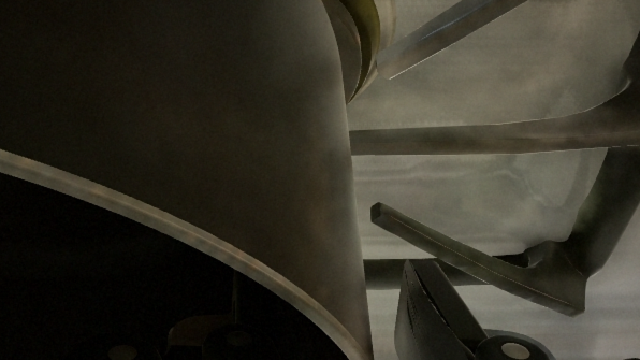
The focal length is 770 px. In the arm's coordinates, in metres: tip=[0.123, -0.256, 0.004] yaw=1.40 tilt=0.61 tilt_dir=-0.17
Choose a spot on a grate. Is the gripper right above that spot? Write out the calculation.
Grate: pixel (606, 215)
Spot straight below the gripper: (326, 201)
Offset right in the picture ~ 0.112 m
Offset up in the picture ~ -0.063 m
Picture right, in the arm's axes = (cos(yaw), sin(yaw)) = (cos(1.40), sin(1.40)) = (0.170, 0.985)
Picture up, in the arm's axes = (-sin(yaw), cos(yaw)) = (-0.985, 0.170)
Move = offset right * picture right + offset up * picture up = 0.112 * (0.170, 0.985) + (-0.063) * (-0.985, 0.170) = (0.081, 0.100) m
Target = tip + move = (0.123, -0.256) + (0.081, 0.100) = (0.204, -0.156) m
Length of the move = sqrt(0.081**2 + 0.100**2) = 0.129 m
Lined up (within 0.02 m)? 0.129 >= 0.02, so no
